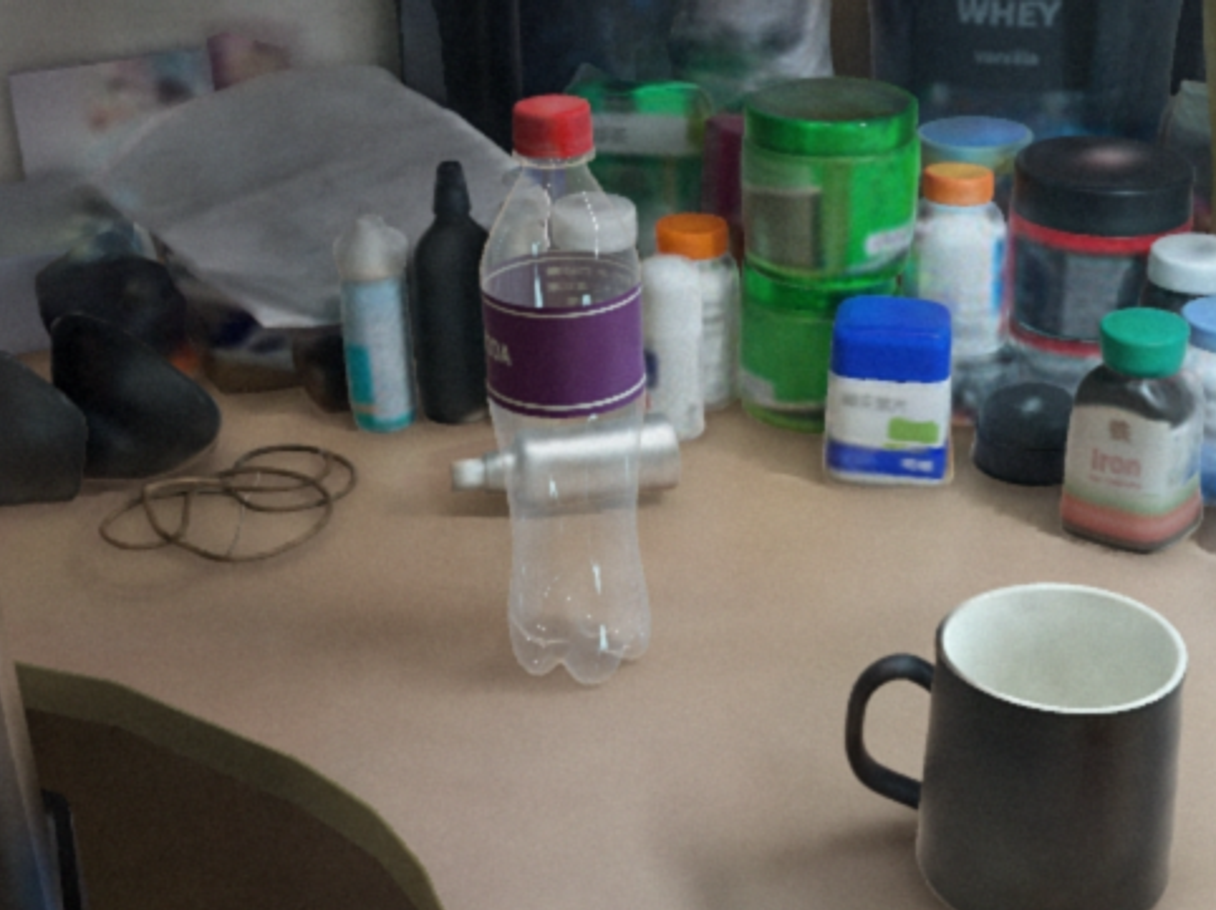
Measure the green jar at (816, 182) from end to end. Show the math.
Physical size ≈ 9.4 cm
Endpoints: (742, 182), (918, 182)
Size in pixels = 918 − 742 = 176 px
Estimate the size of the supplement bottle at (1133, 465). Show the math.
Physical size ≈ 8.8 cm
Endpoints: (1128, 551), (1139, 378)
Size in pixels = √((1139 − 1128)² + (551 − 378)²) = 173 px
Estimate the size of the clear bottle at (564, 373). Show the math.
Physical size ≈ 23.0 cm
Endpoints: (554, 159), (579, 680)
Size in pixels = √((579 − 554)² + (680 − 159)²) = 522 px
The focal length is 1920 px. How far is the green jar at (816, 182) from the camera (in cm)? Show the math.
Distance from the camera = focal length × physical size / size in pixels = 1920 × 9.4 / 176 = 102.5 cm
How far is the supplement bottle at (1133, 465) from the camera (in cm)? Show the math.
Distance from the camera = focal length × physical size / size in pixels = 1920 × 8.8 / 173 = 97.7 cm
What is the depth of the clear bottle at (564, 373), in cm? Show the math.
Distance from the camera = focal length × physical size / size in pixels = 1920 × 23.0 / 522 = 84.6 cm
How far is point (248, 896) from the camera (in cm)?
164.5
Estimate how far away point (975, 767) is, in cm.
68.0
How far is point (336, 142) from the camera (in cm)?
123.2
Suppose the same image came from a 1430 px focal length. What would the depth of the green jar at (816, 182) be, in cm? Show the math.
Distance from the camera = focal length × physical size / size in pixels = 1430 × 9.4 / 176 = 76.4 cm
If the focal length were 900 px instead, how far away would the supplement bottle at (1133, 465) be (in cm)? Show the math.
Distance from the camera = focal length × physical size / size in pixels = 900 × 8.8 / 173 = 45.8 cm
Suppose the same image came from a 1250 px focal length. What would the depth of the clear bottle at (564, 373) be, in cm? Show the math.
Distance from the camera = focal length × physical size / size in pixels = 1250 × 23.0 / 522 = 55.1 cm
